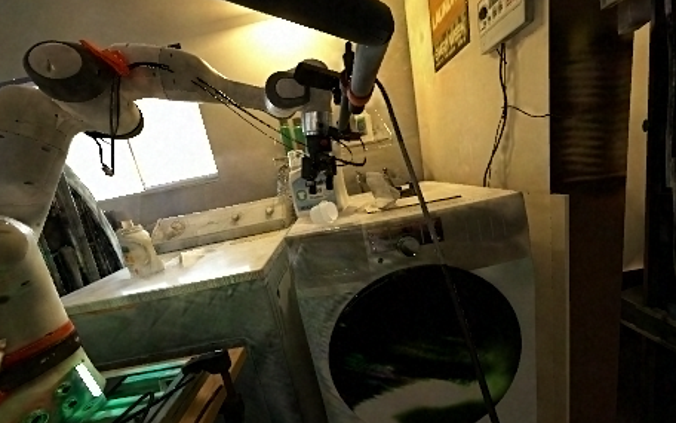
Between the detergent bottle at (138, 260) and the white round container at (317, 217), what's closest to the camera?
=> The white round container
Report the depth value at the surface at (51, 85).
=> 37.5 cm
If I drew a straight line from the surface at (51, 85) to the crumpled cloth at (386, 192), how long would it be?
=> 74.8 cm
